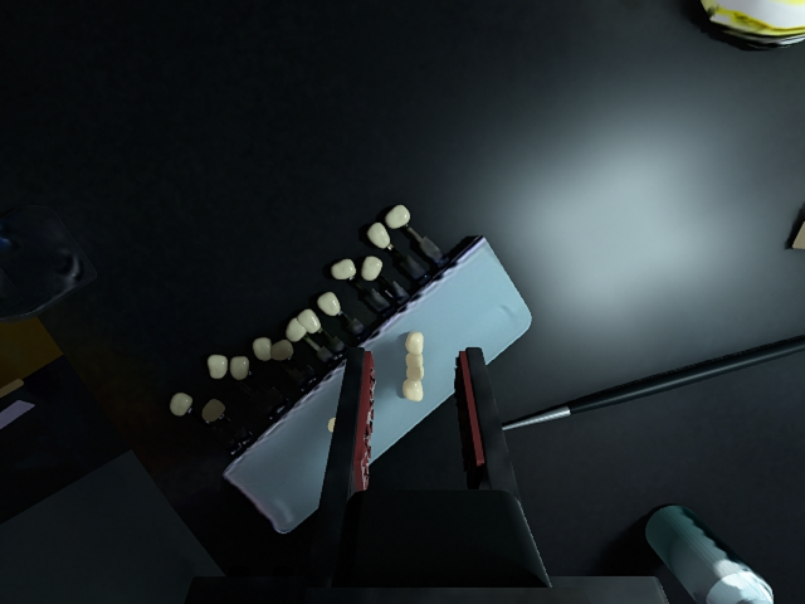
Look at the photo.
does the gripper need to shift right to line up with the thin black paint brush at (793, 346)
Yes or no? Yes
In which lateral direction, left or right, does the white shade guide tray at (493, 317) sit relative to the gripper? right
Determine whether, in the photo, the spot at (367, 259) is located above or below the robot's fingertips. Above
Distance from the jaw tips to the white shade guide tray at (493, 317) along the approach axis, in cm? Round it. 3
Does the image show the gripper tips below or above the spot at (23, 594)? Above
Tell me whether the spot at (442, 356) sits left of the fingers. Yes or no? No
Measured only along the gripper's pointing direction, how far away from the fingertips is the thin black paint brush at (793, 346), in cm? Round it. 3
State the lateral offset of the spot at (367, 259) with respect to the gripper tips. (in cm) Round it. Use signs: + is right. -2
